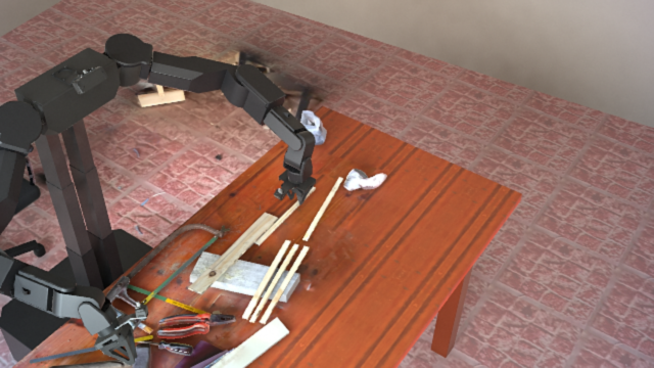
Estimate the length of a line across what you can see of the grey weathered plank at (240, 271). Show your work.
Physical size ≈ 9.9 cm
Opposite edges: (236, 292), (243, 260)
Apparent size = √((243 − 236)² + (292 − 260)²) = 33 px
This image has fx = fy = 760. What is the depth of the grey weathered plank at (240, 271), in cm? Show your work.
Distance = focal length × physical size ÷ apparent size = 760 × 9.9 ÷ 33 = 228.0 cm
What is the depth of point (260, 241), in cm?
228.5
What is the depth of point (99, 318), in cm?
175.1
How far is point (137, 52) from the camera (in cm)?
218.5
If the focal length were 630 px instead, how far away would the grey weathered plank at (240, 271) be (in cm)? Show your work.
Distance = focal length × physical size ÷ apparent size = 630 × 9.9 ÷ 33 = 189.0 cm
